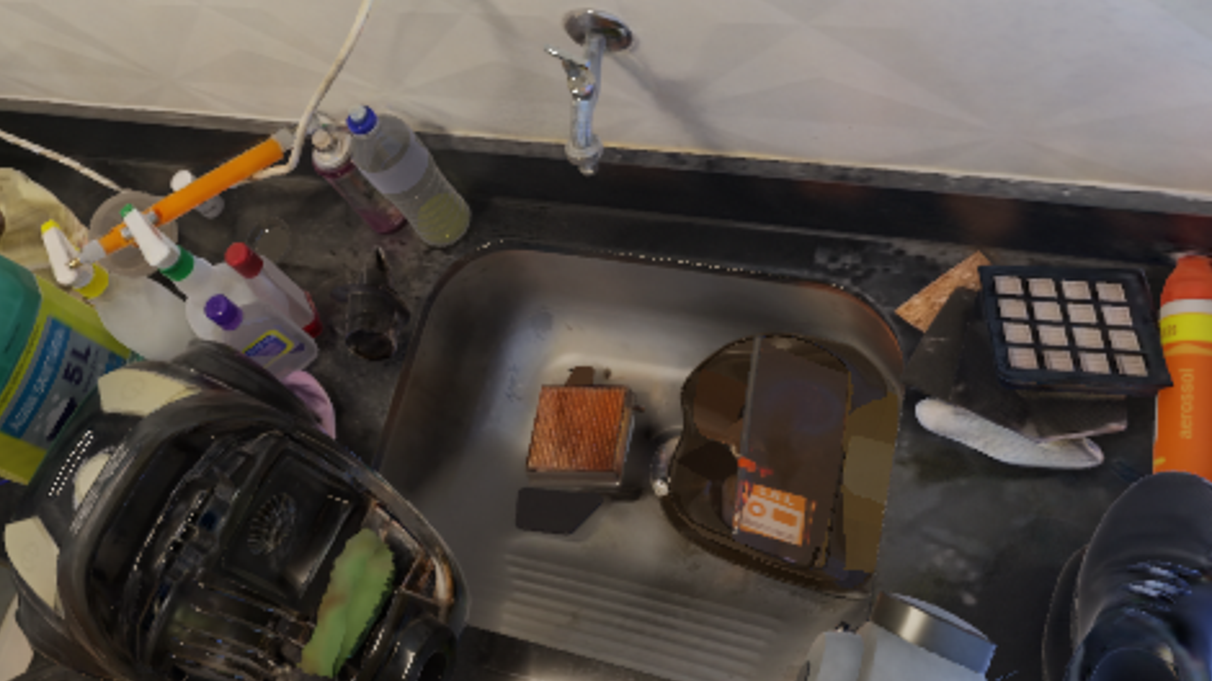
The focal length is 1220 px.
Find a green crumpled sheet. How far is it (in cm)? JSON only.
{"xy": [328, 648], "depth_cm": 106.6}
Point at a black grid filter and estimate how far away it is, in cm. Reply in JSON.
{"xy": [1032, 323], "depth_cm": 98.8}
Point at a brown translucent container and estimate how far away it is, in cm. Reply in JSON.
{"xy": [787, 432], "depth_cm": 119.8}
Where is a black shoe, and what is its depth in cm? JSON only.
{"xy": [1151, 646], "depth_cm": 72.8}
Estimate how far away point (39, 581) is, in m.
1.03
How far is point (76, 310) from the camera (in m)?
1.27
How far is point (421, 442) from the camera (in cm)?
131.2
